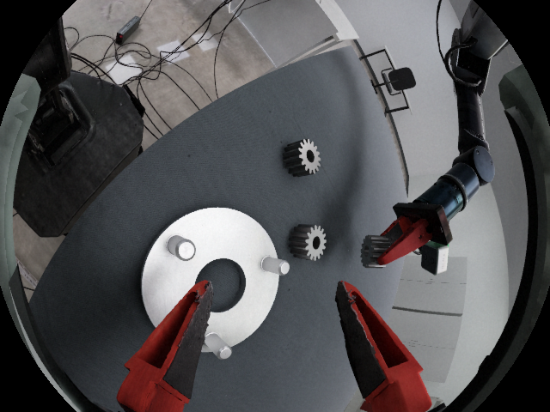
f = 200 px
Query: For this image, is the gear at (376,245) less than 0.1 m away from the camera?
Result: No.
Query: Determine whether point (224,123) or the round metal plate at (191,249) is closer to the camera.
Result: round metal plate at (191,249)
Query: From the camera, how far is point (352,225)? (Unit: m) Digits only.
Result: 0.346
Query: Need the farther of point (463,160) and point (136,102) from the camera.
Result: point (136,102)
